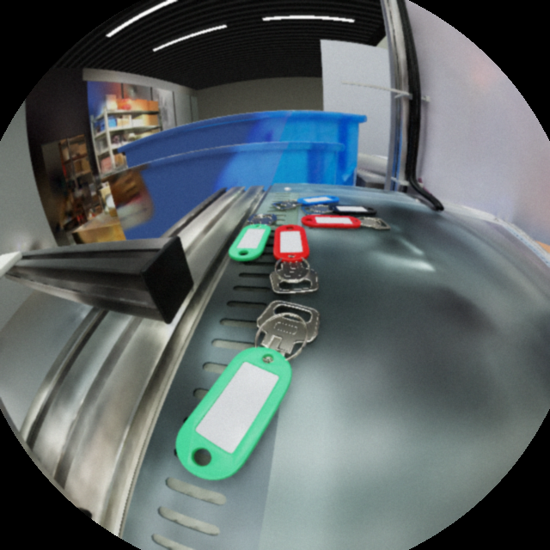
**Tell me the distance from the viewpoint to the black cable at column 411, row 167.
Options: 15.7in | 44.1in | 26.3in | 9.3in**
9.3in

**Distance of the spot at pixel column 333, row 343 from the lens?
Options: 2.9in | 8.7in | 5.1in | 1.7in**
2.9in

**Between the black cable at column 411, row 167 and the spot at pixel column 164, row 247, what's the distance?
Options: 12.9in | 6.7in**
12.9in

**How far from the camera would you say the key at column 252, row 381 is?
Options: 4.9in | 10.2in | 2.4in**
2.4in

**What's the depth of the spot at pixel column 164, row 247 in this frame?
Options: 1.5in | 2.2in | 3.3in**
3.3in

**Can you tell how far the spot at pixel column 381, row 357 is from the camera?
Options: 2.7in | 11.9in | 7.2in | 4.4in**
2.7in

